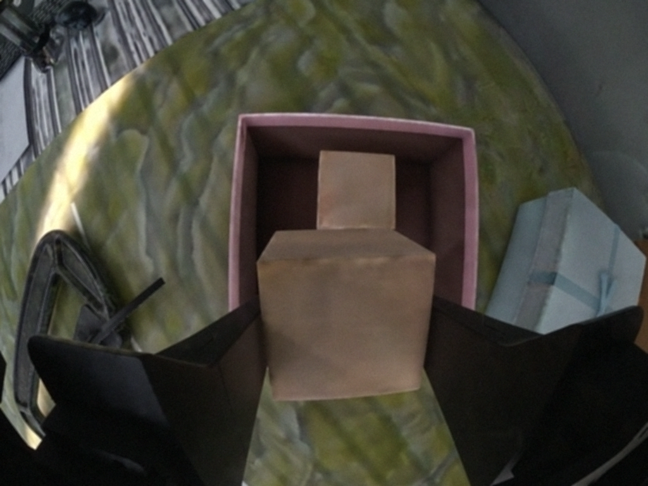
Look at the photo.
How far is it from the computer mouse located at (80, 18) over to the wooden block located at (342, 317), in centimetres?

~46.2 cm

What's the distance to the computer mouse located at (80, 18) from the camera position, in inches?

Close to 8.1 in.

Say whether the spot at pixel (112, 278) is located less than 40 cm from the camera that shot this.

Yes.

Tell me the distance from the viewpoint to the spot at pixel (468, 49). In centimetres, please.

24.3 cm from the camera.

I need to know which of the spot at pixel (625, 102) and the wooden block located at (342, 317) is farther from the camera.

The spot at pixel (625, 102) is further.

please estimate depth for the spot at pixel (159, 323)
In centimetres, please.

I'd say 22.3 cm.

